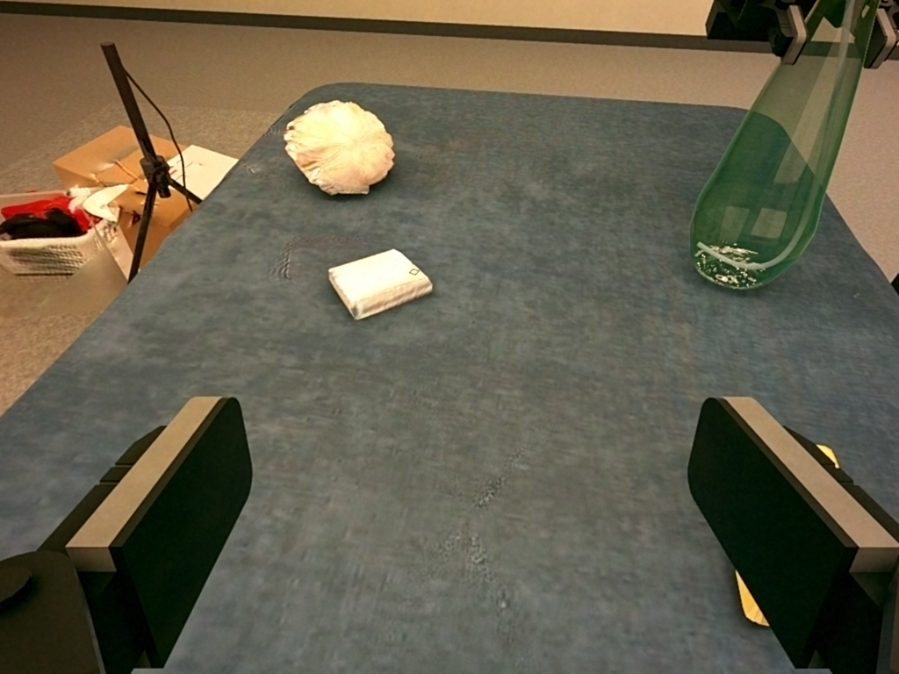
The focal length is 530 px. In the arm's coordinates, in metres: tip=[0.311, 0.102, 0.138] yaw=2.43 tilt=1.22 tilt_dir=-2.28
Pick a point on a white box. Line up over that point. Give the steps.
White box: at (368, 287)
Going straight down, the gripper lands: below the image
Error right in the image ≈ -0.073 m
Error up in the image ≈ 0.292 m
Image right, in the arm's axes = (cos(yaw), sin(yaw)) = (cos(2.43), sin(2.43)) = (-0.757, 0.653)
Image up, in the arm's axes = (-sin(yaw), cos(yaw)) = (-0.653, -0.757)
Move = error right × image right + error up × image up = -0.073 × (-0.757, 0.653) + 0.292 × (-0.653, -0.757) = (-0.135, -0.269) m
Target = tip + move = (0.311, 0.102) + (-0.135, -0.269) = (0.176, -0.167) m
Length of the move = √((-0.135)² + (-0.269)²) = 0.301 m
Lined up already (within 0.02 m)? 0.301 ≥ 0.02, so no
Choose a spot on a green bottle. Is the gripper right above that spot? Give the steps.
Green bottle: at (731, 221)
Going straight down, the gripper lands: below the image
Error right in the image ≈ 0.225 m
Error up in the image ≈ 0.310 m
Image right, in the arm's axes = (cos(yaw), sin(yaw)) = (cos(2.43), sin(2.43)) = (-0.757, 0.653)
Image up, in the arm's axes = (-sin(yaw), cos(yaw)) = (-0.653, -0.757)
Move = error right × image right + error up × image up = 0.225 × (-0.757, 0.653) + 0.310 × (-0.653, -0.757) = (-0.373, -0.088) m
Target = tip + move = (0.311, 0.102) + (-0.373, -0.088) = (-0.062, 0.014) m
Length of the move = √((-0.373)² + (-0.088)²) = 0.383 m
Lined up (within 0.02 m)? 0.383 ≥ 0.02, so no
